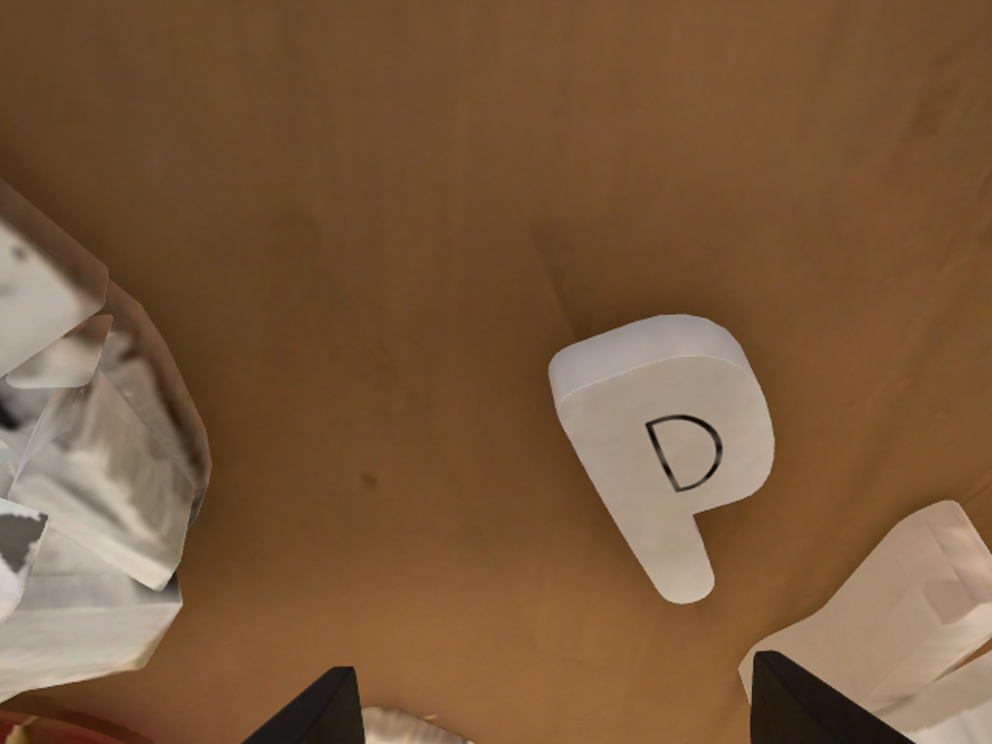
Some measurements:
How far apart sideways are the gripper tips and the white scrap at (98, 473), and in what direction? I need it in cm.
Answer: Left by 5.7 cm
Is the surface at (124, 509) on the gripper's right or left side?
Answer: Left
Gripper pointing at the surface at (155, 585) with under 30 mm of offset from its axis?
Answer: No
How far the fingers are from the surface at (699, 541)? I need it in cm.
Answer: 4.8 cm
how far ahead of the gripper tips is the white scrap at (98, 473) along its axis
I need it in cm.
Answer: 0.7 cm
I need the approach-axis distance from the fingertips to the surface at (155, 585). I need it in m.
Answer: 0.016 m
